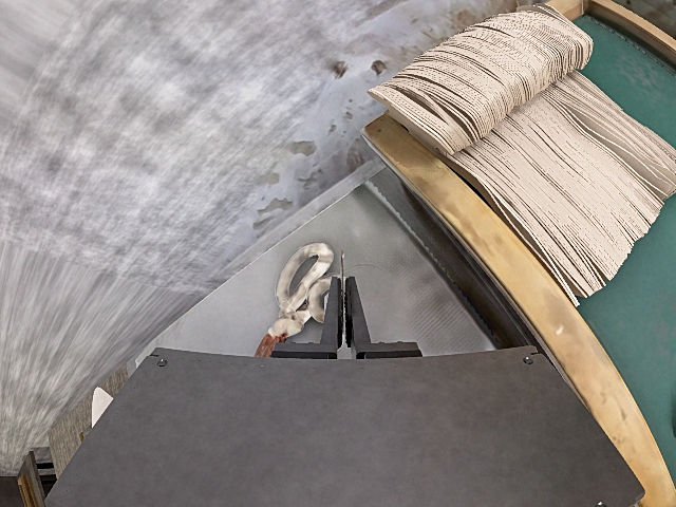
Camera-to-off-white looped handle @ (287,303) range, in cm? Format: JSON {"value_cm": 32.0}
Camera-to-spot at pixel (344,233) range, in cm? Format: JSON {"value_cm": 33.3}
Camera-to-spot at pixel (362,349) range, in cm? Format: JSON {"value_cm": 12.1}
